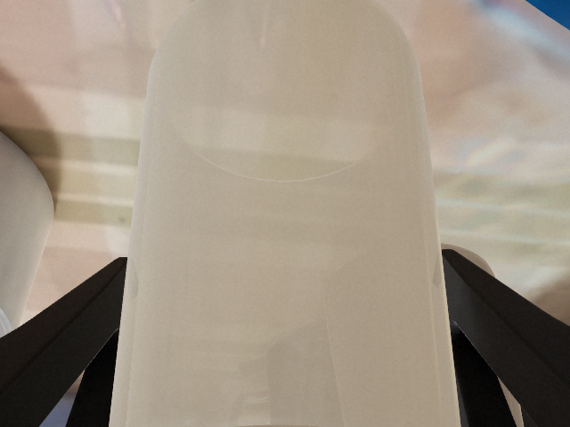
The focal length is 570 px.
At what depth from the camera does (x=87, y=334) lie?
8.9 centimetres

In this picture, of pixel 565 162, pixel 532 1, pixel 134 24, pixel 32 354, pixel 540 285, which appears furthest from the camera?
pixel 540 285

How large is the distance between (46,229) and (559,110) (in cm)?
15.9

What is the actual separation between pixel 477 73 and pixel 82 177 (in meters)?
0.121

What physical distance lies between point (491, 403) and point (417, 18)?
0.292 ft

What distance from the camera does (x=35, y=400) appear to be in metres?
0.073

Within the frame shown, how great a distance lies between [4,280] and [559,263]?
0.629 feet

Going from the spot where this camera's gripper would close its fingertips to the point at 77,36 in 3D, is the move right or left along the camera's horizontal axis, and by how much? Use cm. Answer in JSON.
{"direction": "left", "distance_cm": 5.1}

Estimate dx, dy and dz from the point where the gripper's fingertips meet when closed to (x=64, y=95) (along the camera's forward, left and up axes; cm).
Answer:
(3.8, 6.0, 4.5)

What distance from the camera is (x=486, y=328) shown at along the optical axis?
0.283 ft

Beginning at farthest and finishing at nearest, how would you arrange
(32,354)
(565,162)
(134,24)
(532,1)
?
(565,162) > (134,24) > (532,1) > (32,354)

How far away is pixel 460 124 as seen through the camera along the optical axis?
165mm

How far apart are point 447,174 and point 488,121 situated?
23 millimetres

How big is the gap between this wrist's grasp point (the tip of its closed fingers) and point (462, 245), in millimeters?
114

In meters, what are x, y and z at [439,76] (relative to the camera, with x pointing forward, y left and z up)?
(0.152, -0.041, 0.036)

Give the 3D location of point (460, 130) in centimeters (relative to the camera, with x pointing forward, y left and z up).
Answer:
(16.7, -5.1, 2.4)

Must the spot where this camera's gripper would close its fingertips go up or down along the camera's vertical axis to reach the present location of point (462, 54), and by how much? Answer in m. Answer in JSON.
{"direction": "up", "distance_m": 0.053}

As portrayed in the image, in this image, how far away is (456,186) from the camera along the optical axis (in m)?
0.185

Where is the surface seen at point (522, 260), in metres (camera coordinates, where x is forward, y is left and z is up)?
(0.217, -0.089, -0.018)

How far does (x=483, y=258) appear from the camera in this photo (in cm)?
21.6

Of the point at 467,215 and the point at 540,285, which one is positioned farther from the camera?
the point at 540,285

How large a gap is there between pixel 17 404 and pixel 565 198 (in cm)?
17.7

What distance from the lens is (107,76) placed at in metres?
0.150

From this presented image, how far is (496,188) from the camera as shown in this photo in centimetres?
18.6

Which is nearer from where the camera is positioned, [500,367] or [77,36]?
[500,367]

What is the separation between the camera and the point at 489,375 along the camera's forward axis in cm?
10.1
